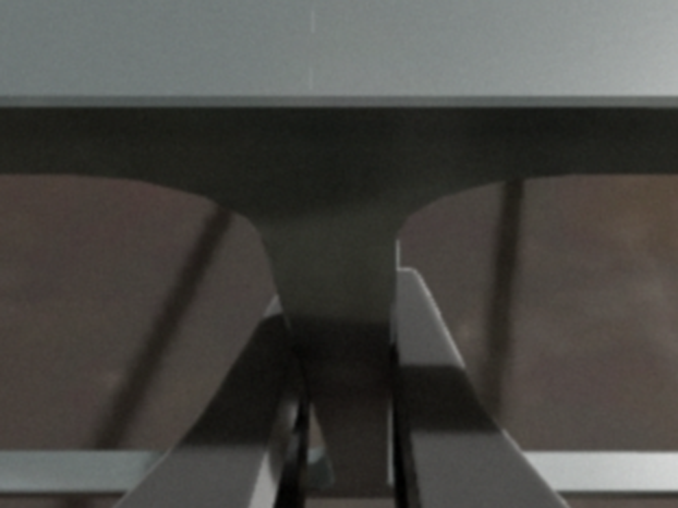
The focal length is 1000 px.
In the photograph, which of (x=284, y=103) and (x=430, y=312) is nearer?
(x=284, y=103)

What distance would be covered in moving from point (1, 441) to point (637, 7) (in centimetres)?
36.5

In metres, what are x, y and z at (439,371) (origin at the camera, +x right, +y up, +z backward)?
(0.010, -0.012, -0.104)

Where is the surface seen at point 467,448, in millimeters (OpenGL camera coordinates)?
(12, -17, -91)

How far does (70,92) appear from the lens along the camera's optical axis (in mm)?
61

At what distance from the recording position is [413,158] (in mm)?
67

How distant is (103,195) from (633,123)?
452 millimetres

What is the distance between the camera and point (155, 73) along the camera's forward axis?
62 mm

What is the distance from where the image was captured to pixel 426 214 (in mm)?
474

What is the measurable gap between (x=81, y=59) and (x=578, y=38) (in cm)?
3.1

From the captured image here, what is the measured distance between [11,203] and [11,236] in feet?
0.082

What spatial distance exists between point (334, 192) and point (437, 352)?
0.129 feet

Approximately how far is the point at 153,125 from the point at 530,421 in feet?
1.108

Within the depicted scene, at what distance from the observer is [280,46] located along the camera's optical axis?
62 mm

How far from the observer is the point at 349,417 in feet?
0.479

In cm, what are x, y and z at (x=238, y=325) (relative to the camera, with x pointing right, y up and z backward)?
(-4.2, -3.0, -42.5)

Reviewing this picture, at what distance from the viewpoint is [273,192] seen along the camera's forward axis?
73 millimetres

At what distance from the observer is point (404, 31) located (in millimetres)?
62

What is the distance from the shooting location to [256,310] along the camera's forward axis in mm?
431
